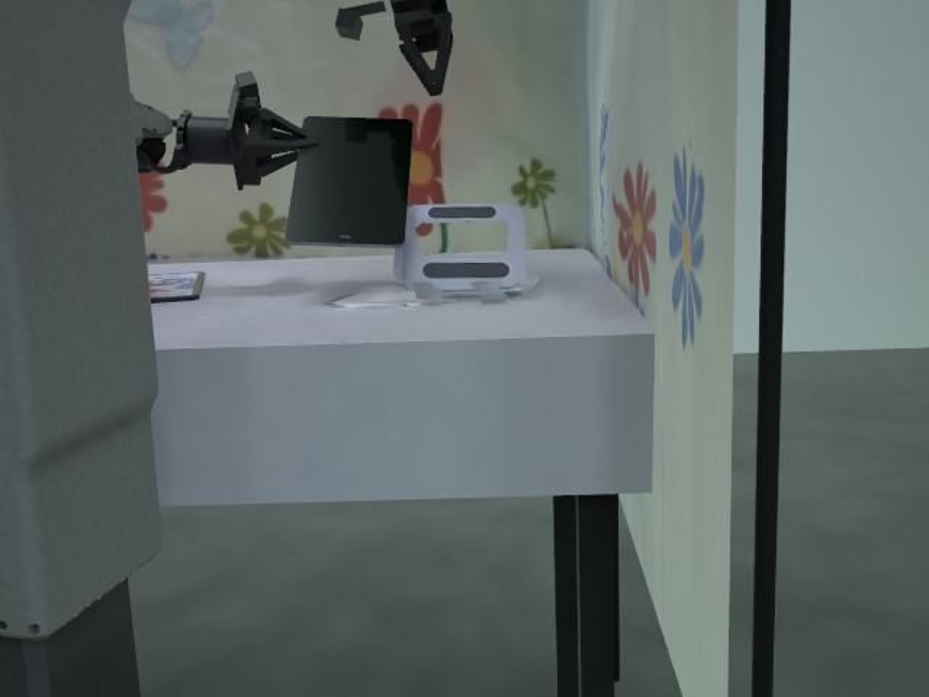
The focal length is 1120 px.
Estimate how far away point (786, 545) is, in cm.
240.9
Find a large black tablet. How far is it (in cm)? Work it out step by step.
Pixel: (365, 164)
Edge pixels: (294, 178), (409, 186)
Size in pixels = √((409 − 294)² + (186 − 178)²) = 115 px
Physical size ≈ 13.7 cm
Depth = focal length × physical size ÷ size in pixels = 1120 × 13.7 ÷ 115 = 133.4 cm
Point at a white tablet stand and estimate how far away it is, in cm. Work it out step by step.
Pixel: (500, 275)
Edge pixels: (395, 253), (525, 250)
Size in pixels = √((525 − 395)² + (253 − 250)²) = 130 px
Physical size ≈ 15.1 cm
Depth = focal length × physical size ÷ size in pixels = 1120 × 15.1 ÷ 130 = 130.1 cm
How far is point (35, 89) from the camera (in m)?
0.680
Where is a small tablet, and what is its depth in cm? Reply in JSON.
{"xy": [173, 283], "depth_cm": 143.1}
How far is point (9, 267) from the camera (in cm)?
66.5
